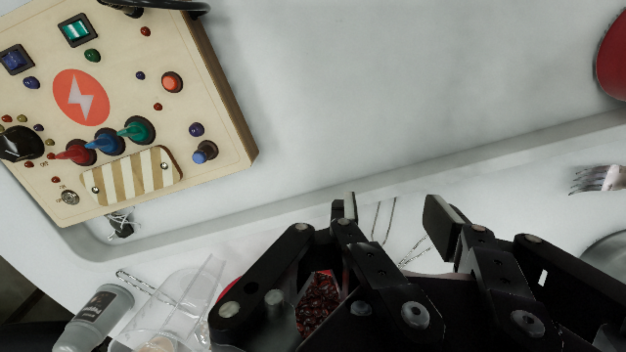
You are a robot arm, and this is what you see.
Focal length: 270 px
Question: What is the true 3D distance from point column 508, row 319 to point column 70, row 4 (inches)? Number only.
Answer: 10.5

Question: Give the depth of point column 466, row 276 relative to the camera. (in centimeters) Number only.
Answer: 9.1

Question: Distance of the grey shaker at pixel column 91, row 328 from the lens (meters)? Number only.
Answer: 0.274

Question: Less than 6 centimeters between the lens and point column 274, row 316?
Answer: no

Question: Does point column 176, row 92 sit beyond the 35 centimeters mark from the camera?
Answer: no

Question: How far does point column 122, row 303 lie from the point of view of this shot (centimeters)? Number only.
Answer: 30.9

